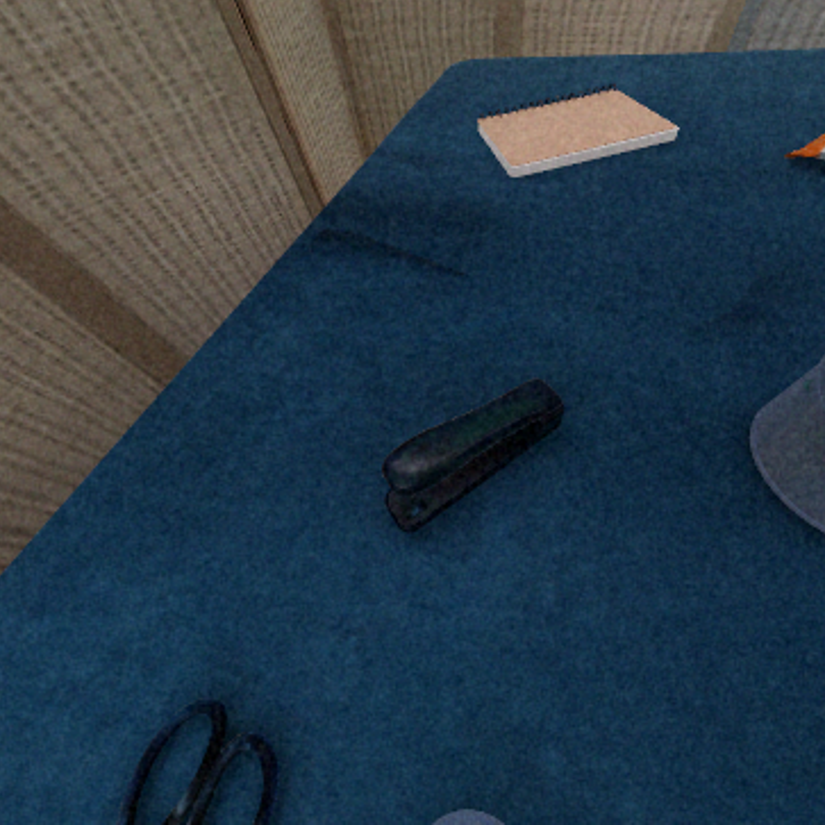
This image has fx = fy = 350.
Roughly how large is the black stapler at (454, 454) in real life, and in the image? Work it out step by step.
Actual size: about 12.1 cm
Endpoints: (385, 504), (549, 387)
Apparent size = sqrt((549 - 385)^2 + (504 - 387)^2) = 201 px
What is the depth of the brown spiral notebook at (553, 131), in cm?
45.0
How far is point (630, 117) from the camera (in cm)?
44.3
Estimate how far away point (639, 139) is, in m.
0.414
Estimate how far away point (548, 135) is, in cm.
43.9
